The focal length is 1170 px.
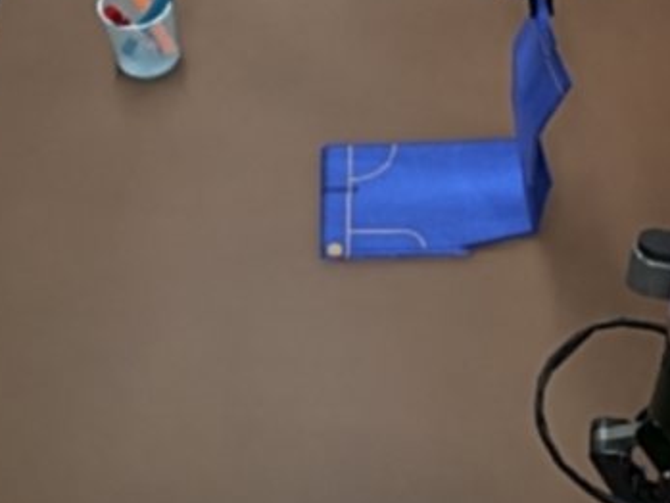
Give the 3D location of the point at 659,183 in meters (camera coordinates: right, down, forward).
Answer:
(0.377, -0.079, 1.351)

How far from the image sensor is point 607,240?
4.296 ft

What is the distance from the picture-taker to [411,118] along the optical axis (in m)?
1.424

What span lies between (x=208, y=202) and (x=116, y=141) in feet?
0.509

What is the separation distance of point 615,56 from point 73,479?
2.713 ft

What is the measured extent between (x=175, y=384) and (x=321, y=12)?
56.7 centimetres

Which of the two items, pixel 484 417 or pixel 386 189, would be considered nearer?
pixel 484 417

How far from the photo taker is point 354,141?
4.618 ft

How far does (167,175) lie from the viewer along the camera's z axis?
1391 mm

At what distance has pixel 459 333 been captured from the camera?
1.252 meters

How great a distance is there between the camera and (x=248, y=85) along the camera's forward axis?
4.812 ft

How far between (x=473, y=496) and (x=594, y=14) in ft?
2.250

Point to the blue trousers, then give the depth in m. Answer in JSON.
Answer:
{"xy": [465, 179], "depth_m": 1.356}

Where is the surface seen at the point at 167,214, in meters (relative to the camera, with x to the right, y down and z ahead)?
(-0.195, -0.044, 1.359)

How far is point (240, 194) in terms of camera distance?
137.0cm

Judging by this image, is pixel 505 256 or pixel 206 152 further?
pixel 206 152

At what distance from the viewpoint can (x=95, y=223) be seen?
1.356 metres
